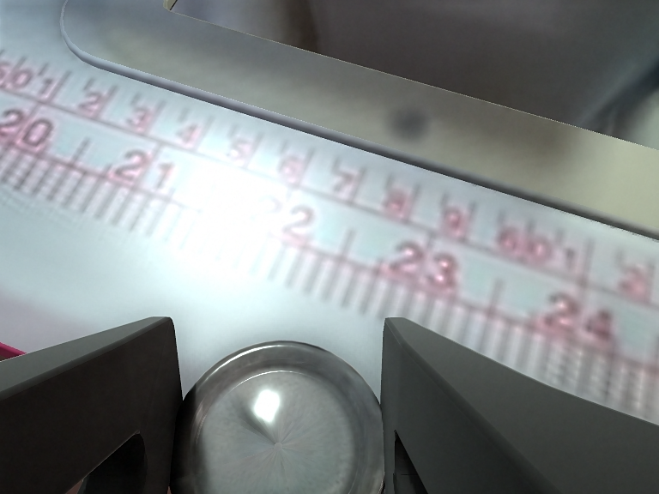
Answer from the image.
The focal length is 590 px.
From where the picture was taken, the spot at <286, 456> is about 2.7 in away.
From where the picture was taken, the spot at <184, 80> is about 4.3 in away.
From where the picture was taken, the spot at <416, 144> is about 4.1 in away.
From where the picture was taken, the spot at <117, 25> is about 4.5 in away.
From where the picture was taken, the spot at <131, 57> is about 4.4 in away.
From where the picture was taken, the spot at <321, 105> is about 4.2 in away.
